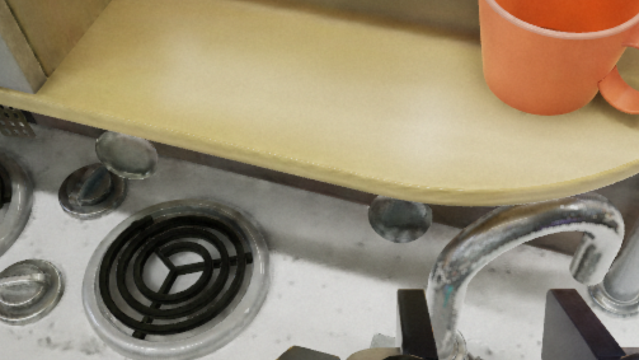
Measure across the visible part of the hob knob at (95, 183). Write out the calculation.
True span ~ 3.6 cm
Endpoints: (68, 197), (111, 175)
Apparent span = sqrt((111 - 68)**2 + (197 - 175)**2) = 48 px
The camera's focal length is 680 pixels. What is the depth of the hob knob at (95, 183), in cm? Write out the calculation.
Depth = focal length * true span / apparent span = 680 * 3.6 / 48 = 51.0 cm
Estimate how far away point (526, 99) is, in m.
0.242
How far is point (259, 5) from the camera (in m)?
0.287
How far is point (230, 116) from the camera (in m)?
0.252
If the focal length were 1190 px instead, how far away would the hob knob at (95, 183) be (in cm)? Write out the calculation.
Depth = focal length * true span / apparent span = 1190 * 3.6 / 48 = 89.2 cm
